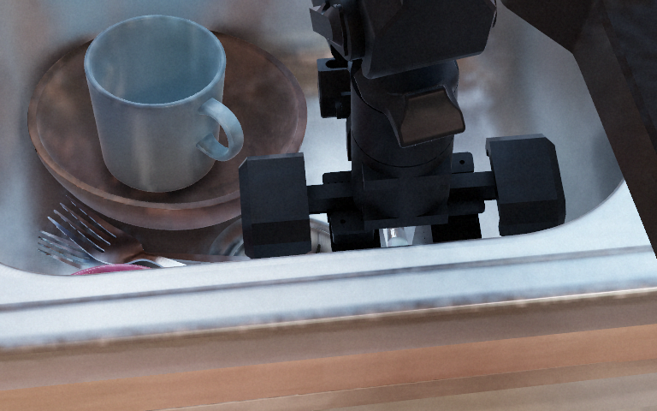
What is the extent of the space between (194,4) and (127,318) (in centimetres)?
43.4

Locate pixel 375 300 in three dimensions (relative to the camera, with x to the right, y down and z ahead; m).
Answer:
(0.022, 0.043, 0.734)

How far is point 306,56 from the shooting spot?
1148 millimetres

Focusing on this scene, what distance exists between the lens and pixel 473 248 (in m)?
0.76

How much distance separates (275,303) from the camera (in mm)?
735

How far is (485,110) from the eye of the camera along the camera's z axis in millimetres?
1123

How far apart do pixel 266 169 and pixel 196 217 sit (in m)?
0.11

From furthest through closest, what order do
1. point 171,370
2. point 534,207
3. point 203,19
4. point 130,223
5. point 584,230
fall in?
point 203,19 → point 130,223 → point 534,207 → point 584,230 → point 171,370

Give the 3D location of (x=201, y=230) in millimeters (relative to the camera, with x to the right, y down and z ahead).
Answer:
(-85, 17, 1063)

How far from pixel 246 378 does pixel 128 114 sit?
1.096 ft

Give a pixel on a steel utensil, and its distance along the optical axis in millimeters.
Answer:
(90, 261), 1033 millimeters

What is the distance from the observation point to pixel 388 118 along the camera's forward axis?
0.82m

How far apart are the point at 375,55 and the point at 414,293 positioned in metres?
0.12

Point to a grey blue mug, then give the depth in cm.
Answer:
[180, 60], 108.5 cm

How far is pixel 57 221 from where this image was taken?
3.451ft

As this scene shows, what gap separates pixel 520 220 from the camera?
914 mm

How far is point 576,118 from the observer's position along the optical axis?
3.122ft

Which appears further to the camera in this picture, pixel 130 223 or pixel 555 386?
pixel 130 223

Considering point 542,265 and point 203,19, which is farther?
point 203,19
